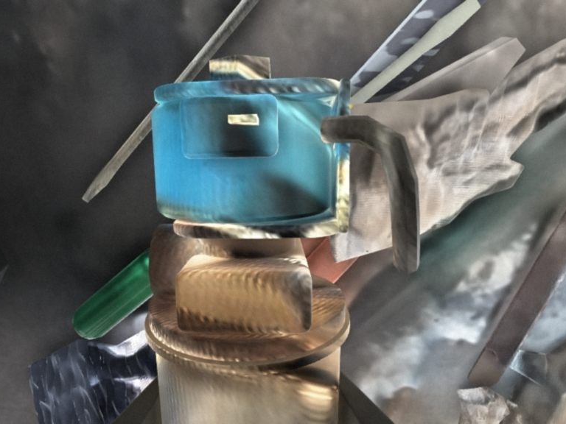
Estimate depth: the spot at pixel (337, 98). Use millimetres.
71 mm.

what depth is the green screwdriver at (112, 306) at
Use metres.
0.183 m.

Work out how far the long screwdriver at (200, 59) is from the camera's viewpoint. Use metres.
0.154 m.

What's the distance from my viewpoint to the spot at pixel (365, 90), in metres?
0.171 m.

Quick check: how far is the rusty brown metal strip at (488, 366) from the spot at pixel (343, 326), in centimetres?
21.7 cm.

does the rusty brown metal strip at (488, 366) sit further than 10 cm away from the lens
Yes.

